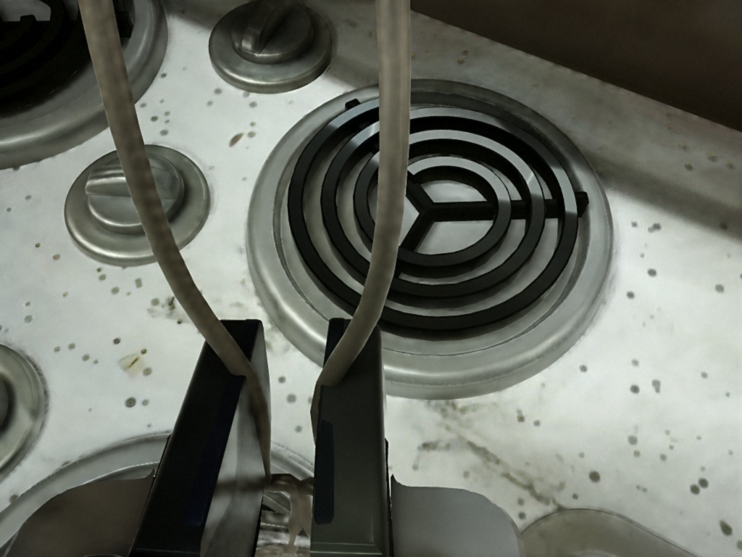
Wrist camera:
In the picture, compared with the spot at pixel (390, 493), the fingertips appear higher.
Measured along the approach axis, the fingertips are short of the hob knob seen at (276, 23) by 225 millimeters.
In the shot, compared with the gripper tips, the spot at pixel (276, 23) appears higher.
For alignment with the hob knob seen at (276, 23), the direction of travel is left.
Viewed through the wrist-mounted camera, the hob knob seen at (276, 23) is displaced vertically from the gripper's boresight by 7 millimeters up.
